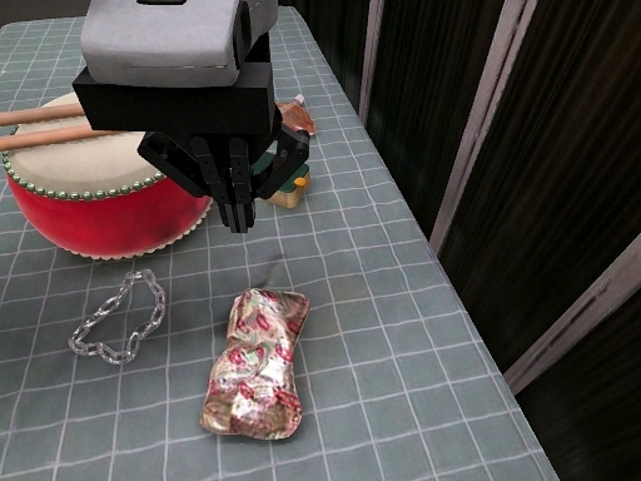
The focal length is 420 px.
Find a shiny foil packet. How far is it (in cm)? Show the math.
Pixel: (253, 396)
Edge pixels: (248, 435), (265, 289)
Size in the image = sqrt((265 - 248)**2 + (435 - 289)**2) = 147 px
Real size ~ 14.7 cm
Distance = focal length * real size / size in the image = 420 * 14.7 / 147 = 42.0 cm
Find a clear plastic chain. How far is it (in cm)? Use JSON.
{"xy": [79, 331], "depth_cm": 45.9}
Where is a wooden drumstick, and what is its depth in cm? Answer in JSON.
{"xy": [80, 132], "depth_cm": 47.0}
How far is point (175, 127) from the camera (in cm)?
20.9
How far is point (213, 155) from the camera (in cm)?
29.8
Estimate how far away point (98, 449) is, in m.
0.394
